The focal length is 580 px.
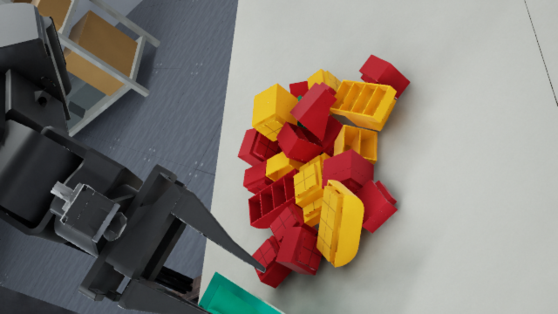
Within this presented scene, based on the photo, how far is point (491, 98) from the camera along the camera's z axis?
458 millimetres

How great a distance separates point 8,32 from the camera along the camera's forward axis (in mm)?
598

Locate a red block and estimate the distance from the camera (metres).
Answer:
(371, 191), 0.479 metres

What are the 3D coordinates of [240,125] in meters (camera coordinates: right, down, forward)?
(-0.048, -0.039, 0.715)

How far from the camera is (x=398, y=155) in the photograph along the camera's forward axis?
1.643 ft

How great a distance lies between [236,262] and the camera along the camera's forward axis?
59.1 cm

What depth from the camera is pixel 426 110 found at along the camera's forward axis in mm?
502

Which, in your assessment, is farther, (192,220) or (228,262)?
(228,262)

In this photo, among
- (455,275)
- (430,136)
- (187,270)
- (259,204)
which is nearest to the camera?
(455,275)

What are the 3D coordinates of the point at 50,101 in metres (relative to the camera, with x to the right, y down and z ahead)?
(-0.227, -0.055, 0.578)

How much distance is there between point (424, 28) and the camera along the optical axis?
1.824 feet

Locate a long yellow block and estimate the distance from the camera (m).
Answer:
(360, 99), 0.524 m

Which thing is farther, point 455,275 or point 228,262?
point 228,262

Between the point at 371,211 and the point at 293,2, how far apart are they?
394mm

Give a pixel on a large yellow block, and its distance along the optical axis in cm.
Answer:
[343, 242], 46.7 cm

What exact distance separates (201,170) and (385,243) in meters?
1.922

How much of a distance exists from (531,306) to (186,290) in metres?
1.528

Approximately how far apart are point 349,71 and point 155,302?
1.070 feet

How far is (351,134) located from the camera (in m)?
0.534

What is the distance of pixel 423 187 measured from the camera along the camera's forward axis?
0.464 m
